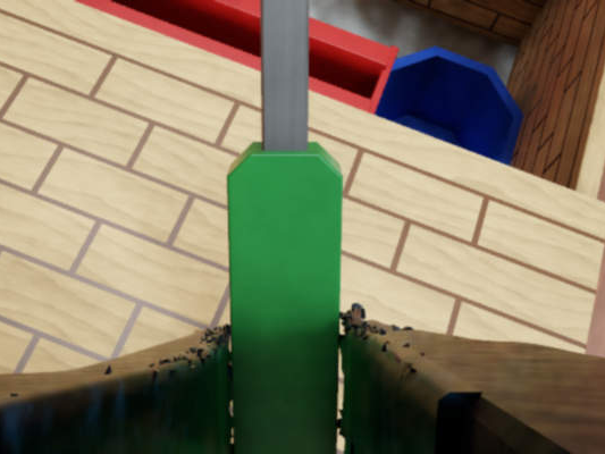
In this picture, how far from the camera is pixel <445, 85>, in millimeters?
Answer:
330
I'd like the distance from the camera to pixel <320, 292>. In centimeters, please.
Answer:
8.5
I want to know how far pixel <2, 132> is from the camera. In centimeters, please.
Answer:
17.8
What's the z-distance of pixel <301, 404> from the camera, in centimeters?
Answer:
9.0
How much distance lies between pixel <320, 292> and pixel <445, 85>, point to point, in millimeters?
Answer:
260
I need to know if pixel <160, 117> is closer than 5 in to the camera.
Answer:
no
